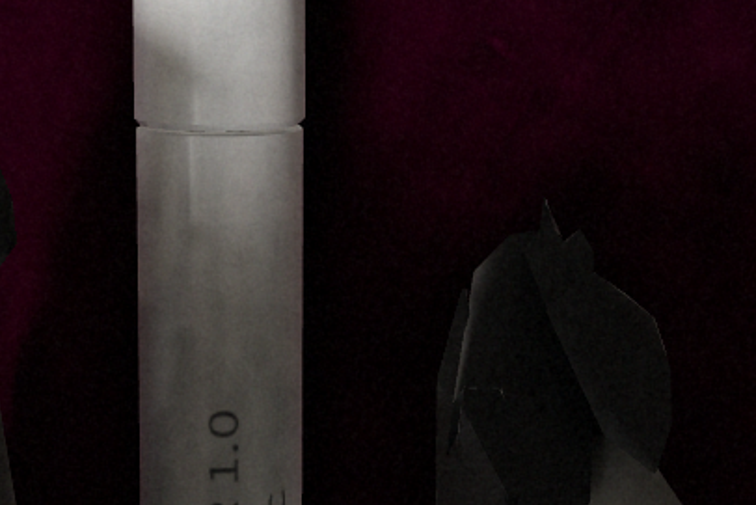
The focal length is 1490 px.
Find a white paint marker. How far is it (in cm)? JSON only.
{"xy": [248, 472], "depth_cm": 13.2}
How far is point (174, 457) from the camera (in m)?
0.132
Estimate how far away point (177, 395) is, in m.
0.131
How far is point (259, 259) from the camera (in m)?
0.130
